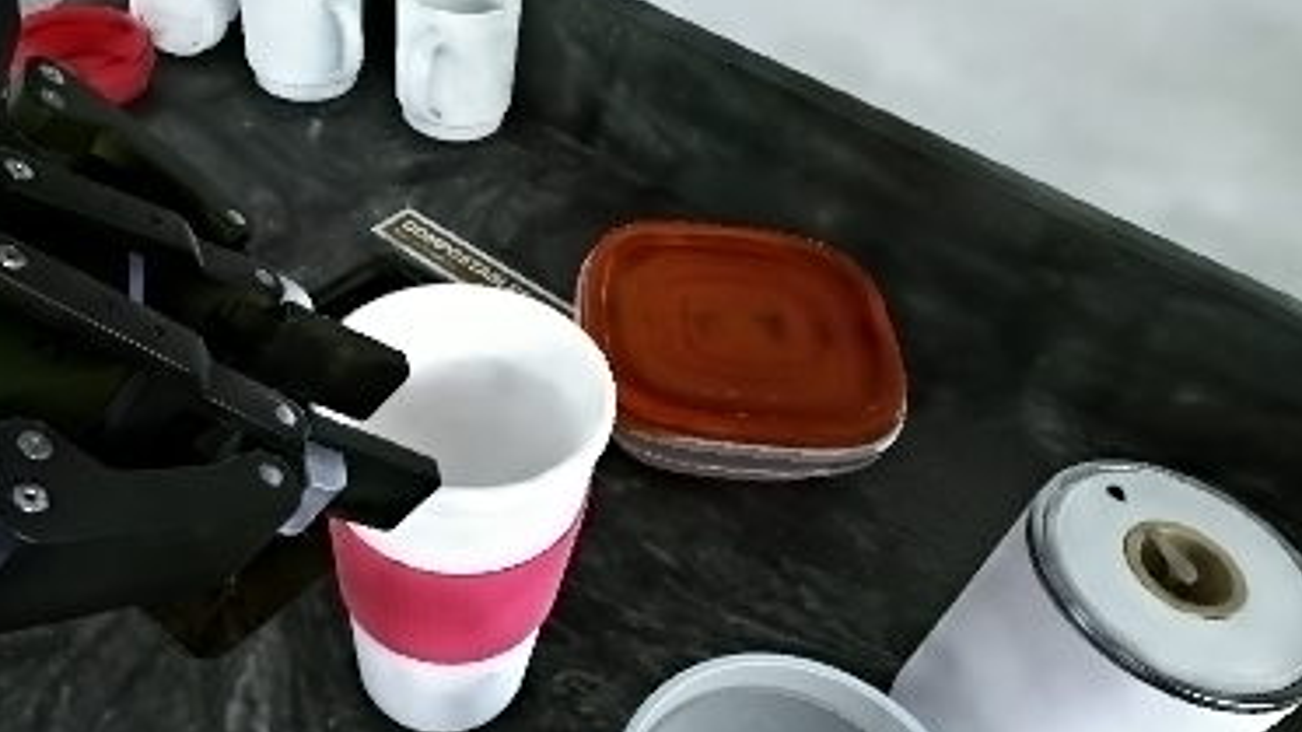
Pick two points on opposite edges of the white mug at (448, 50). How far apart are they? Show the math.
Real size ≈ 7.3 cm
Edges: (399, 48), (514, 53)
Apparent size = √((514 − 399)² + (53 − 48)²) = 115 px
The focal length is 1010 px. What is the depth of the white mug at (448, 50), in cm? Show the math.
Depth = focal length × real size ÷ apparent size = 1010 × 7.3 ÷ 115 = 64.1 cm
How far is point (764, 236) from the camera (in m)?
0.542
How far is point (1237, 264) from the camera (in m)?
0.492
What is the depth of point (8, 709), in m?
0.383
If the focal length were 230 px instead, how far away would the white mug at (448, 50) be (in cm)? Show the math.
Depth = focal length × real size ÷ apparent size = 230 × 7.3 ÷ 115 = 14.6 cm
